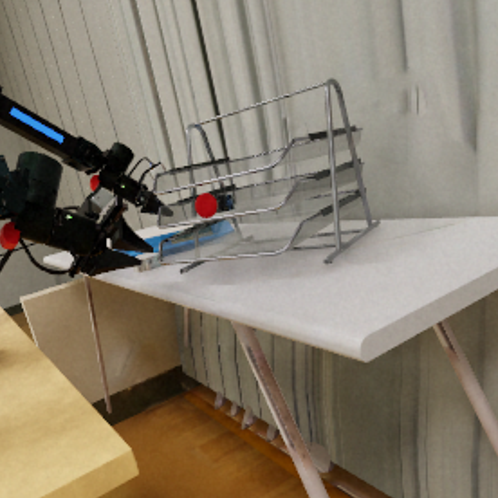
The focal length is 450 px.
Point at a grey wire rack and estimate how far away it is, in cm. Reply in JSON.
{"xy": [293, 199], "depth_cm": 62.5}
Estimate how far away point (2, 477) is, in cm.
36.1
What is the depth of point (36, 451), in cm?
38.7
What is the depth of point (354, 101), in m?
0.87
